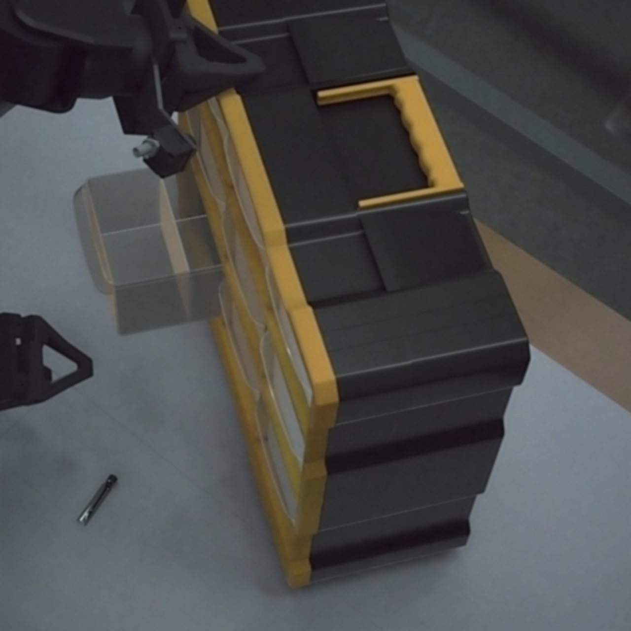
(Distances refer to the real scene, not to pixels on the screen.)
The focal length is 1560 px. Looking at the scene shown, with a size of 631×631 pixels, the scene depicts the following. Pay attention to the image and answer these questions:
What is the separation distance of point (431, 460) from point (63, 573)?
332 millimetres

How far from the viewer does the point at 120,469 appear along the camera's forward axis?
130.7cm

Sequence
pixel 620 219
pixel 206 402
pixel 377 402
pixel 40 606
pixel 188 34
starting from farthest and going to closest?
1. pixel 620 219
2. pixel 206 402
3. pixel 40 606
4. pixel 188 34
5. pixel 377 402

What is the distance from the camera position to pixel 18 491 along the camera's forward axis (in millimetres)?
1289

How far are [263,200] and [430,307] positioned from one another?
0.458 ft

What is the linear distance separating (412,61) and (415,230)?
4.441 ft

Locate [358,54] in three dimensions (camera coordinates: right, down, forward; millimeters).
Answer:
(32, -194, 1165)

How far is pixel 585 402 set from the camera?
54.18 inches

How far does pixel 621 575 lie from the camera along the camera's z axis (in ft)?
4.217

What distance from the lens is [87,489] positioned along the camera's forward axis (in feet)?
4.246

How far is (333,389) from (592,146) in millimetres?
1447

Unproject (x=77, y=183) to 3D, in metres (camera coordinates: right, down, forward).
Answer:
(-0.224, -0.124, 1.471)

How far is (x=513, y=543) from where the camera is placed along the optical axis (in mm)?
1294

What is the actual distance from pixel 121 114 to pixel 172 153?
106 mm

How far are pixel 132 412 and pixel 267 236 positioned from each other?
0.332 meters

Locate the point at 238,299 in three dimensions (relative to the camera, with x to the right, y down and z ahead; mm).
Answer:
(-62, -13, 1264)

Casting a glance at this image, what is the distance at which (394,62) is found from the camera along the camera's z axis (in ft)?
3.831

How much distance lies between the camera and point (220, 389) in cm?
135.7

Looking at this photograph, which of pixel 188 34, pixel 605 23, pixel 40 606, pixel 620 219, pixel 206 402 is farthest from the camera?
pixel 605 23

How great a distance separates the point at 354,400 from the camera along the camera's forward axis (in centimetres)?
101.0

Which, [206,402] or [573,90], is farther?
[573,90]

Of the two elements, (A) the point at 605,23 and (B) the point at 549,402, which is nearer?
(B) the point at 549,402

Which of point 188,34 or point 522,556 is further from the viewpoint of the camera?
point 522,556
